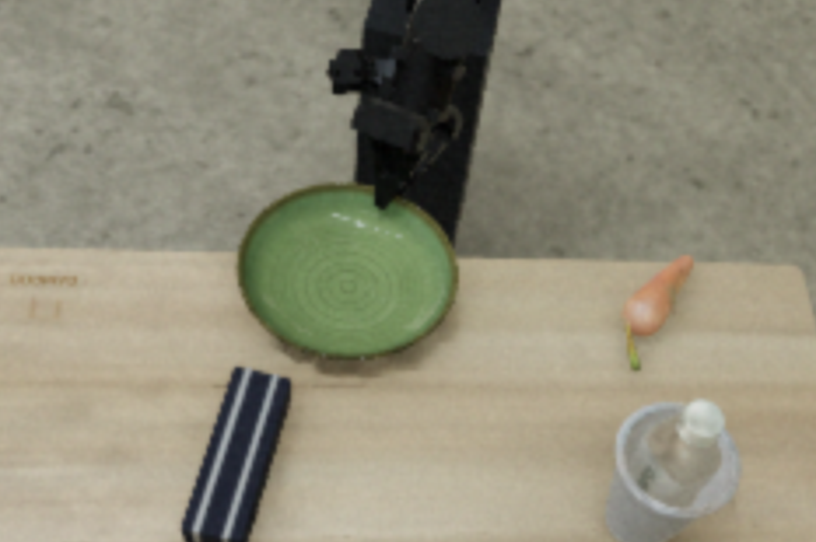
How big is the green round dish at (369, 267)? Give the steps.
Actual size ≈ 20.0 cm
Edges: (239, 271), (457, 271)
Size in the image = 457 - 239 = 218 px
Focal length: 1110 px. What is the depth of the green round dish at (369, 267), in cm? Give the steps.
Distance from the camera = focal length · actual size / size in the image = 1110 · 20.0 / 218 = 101.8 cm
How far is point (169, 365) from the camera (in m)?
0.989
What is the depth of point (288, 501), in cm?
95.0
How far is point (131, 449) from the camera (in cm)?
94.6
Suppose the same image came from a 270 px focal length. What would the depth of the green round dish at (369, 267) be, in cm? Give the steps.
Distance from the camera = focal length · actual size / size in the image = 270 · 20.0 / 218 = 24.8 cm
